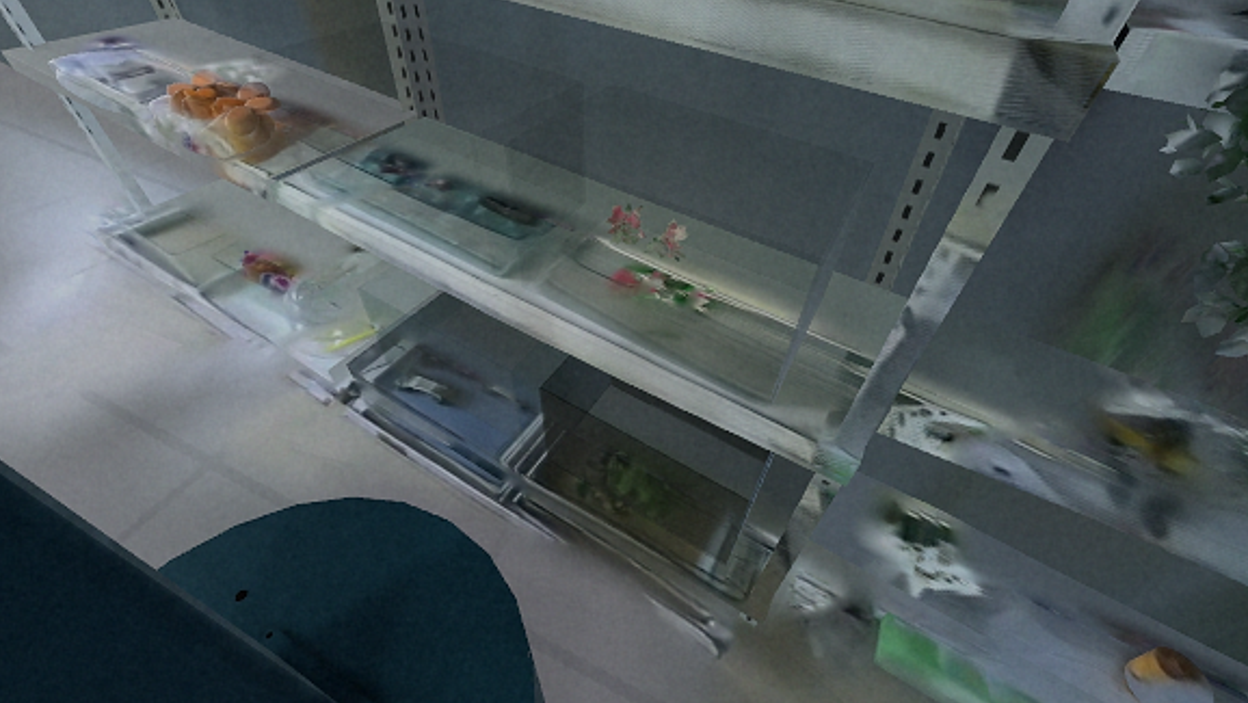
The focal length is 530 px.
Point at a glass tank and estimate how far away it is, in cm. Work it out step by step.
Location: (619, 466)
Opposite edges: (540, 405), (750, 509)
Size in pixels = √((750 − 540)² + (509 − 405)²) = 234 px
Actual size ≈ 36.5 cm
Depth = focal length × actual size / size in pixels = 530 × 36.5 / 234 = 82.7 cm
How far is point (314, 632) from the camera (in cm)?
62.3
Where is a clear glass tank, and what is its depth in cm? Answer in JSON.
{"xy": [414, 139], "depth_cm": 64.3}
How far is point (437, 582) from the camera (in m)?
0.672
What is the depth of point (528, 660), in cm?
61.9
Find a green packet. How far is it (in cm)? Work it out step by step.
Location: (967, 688)
Opposite edges: (922, 691), (948, 647)
Size in pixels = √((948 − 922)² + (691 − 647)²) = 51 px
Actual size ≈ 8.1 cm
Depth = focal length × actual size / size in pixels = 530 × 8.1 / 51 = 84.2 cm
